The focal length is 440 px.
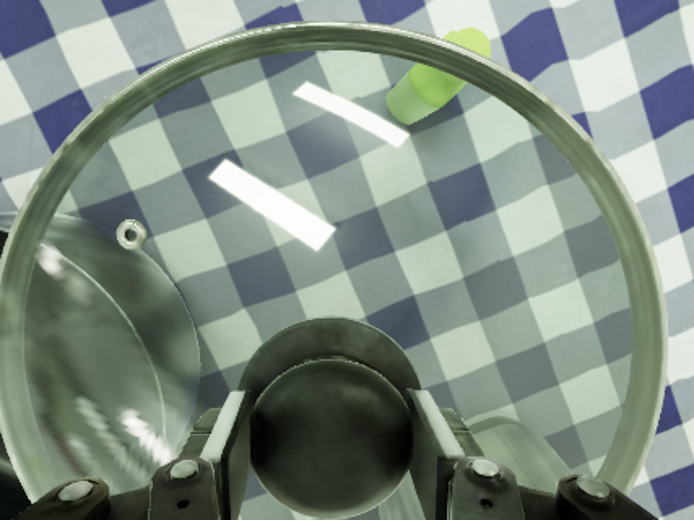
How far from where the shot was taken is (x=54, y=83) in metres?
0.316

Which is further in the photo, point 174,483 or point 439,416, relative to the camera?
point 439,416

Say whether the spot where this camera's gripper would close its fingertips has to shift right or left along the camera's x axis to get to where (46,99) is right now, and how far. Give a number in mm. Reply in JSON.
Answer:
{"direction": "left", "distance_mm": 222}

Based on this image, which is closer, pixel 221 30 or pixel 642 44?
pixel 221 30

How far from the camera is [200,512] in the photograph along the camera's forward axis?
0.076 meters

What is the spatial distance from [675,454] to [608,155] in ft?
0.888

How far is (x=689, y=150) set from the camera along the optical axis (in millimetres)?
359

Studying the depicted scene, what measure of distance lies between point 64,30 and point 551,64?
0.364 meters

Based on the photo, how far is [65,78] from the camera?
0.316m

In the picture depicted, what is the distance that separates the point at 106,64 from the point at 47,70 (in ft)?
0.145

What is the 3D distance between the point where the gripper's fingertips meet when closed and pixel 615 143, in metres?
0.335

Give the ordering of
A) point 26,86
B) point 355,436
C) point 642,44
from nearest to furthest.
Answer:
point 355,436
point 26,86
point 642,44

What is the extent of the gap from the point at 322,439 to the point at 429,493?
2.8cm

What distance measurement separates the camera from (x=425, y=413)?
0.379ft

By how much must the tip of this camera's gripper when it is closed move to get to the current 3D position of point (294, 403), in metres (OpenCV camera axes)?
(-0.008, -0.011, -0.023)

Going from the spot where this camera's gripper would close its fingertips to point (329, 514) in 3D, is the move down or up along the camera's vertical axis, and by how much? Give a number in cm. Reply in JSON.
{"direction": "down", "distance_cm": 2.3}

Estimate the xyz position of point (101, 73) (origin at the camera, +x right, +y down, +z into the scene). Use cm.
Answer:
(-18.4, -13.9, 31.7)

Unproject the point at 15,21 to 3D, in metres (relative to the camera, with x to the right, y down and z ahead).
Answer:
(-0.244, -0.175, 0.307)

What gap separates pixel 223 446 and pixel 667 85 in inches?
16.13

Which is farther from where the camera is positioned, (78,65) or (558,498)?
(78,65)

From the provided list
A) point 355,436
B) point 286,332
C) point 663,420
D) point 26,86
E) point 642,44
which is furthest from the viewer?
point 663,420

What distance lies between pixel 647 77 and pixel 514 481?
373mm

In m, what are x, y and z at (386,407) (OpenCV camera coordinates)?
(0.010, 0.039, 0.117)

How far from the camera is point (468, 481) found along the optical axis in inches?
3.45

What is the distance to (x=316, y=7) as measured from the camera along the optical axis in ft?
1.055

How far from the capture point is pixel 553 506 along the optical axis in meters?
0.089

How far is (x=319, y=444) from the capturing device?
0.111 meters
